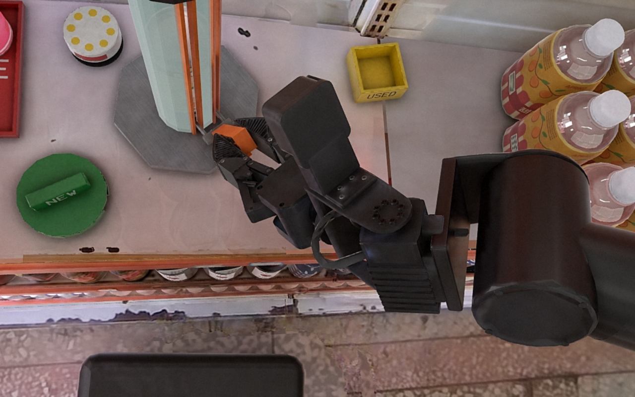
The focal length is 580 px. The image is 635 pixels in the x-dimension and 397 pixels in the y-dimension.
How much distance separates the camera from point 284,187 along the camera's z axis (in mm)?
477

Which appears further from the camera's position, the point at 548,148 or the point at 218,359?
the point at 218,359

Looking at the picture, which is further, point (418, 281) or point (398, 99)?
point (398, 99)

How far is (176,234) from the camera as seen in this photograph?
644mm

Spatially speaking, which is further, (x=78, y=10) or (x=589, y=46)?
(x=78, y=10)

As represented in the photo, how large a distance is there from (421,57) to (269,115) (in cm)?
41.4

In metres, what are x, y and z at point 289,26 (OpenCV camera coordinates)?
(-0.035, -0.216, 0.723)

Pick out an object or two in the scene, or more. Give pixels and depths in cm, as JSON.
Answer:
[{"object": "fork", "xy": [235, 135], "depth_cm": 56.2}, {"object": "short white cylinder", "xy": [99, 35], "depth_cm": 64.4}, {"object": "lid", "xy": [56, 209], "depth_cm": 61.3}, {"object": "tub", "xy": [376, 71], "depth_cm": 72.3}]

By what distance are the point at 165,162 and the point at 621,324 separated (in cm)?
47.2

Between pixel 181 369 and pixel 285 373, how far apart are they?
0.27 metres

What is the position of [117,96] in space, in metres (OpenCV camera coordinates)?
(-0.225, -0.115, 0.650)

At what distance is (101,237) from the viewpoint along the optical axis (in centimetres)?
63.0

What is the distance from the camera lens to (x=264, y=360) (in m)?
1.53

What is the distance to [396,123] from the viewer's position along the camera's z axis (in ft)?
2.36

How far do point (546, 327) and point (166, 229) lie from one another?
16.51 inches

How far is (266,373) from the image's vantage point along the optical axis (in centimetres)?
151.1

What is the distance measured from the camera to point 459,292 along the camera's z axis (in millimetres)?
414

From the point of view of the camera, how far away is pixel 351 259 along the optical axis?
1.346 feet
